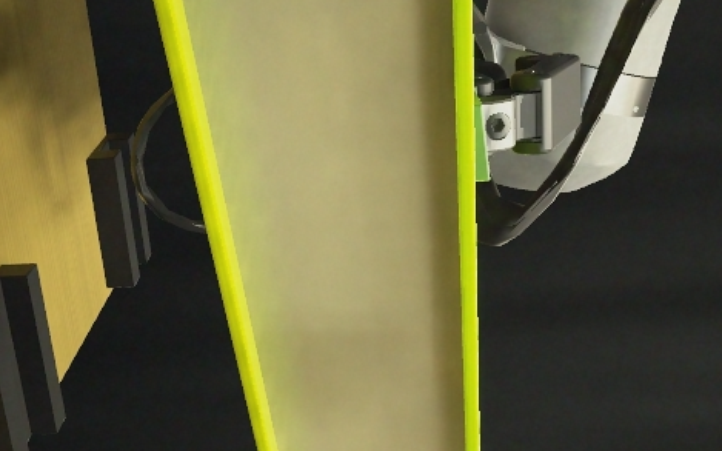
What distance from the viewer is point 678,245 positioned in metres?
1.222

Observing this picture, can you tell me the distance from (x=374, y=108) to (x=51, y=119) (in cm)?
41.6

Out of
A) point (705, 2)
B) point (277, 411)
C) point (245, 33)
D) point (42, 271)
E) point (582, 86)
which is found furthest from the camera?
point (705, 2)

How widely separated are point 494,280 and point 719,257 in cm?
24.6

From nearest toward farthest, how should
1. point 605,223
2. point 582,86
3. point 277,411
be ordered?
point 277,411 < point 582,86 < point 605,223

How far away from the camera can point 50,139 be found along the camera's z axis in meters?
0.541

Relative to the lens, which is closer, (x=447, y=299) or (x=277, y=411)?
(x=447, y=299)

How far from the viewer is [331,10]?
0.484 ft

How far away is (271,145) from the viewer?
0.163 metres

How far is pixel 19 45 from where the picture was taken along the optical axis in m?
0.506

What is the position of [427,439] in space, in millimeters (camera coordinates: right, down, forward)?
(12, 39, 206)

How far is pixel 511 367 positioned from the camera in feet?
4.074

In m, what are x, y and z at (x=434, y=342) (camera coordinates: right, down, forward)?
(0.012, 0.019, 0.189)

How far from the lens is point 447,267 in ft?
0.581

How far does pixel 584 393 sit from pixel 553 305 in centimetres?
10.6

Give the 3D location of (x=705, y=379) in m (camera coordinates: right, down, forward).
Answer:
(0.380, 0.170, 1.239)

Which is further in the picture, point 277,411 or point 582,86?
point 582,86

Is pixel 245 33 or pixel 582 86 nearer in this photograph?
pixel 245 33

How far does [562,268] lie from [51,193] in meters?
0.789

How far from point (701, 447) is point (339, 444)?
3.781ft

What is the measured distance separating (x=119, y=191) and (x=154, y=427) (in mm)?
735

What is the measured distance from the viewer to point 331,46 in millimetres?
151

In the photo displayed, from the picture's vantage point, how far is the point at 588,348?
1231 millimetres
